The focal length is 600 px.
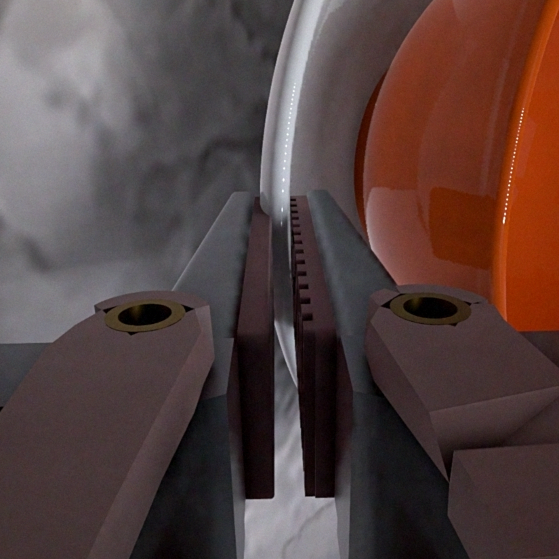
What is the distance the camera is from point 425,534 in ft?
0.152

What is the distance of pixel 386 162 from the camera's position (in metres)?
0.113

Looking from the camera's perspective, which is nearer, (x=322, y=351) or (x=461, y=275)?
(x=322, y=351)

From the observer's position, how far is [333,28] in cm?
12.0

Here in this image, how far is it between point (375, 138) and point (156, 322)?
0.084 m

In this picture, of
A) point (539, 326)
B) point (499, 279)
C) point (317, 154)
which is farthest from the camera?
point (539, 326)

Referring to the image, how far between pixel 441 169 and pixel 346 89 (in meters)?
0.046

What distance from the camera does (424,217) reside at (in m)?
0.103

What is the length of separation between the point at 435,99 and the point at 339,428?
6.6 cm

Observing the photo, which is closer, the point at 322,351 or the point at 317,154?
the point at 322,351

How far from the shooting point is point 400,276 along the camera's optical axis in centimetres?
11.7

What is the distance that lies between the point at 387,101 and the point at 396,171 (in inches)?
0.63

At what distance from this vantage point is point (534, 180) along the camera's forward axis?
178mm

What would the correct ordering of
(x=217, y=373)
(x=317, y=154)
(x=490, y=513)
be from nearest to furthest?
1. (x=490, y=513)
2. (x=217, y=373)
3. (x=317, y=154)

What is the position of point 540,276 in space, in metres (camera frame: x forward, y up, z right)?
(0.174, 0.001, 0.076)

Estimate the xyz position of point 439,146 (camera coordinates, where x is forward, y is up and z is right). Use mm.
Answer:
(98, 22, 26)

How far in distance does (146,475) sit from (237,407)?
23 mm

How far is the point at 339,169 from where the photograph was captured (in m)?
0.139

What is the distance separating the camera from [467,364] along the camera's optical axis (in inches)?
1.44

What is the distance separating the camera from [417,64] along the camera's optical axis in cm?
10.8

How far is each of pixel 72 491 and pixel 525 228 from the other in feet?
0.573

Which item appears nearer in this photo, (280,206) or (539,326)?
(280,206)

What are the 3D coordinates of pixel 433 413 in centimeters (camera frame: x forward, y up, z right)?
(3.2, -0.7, 0.8)
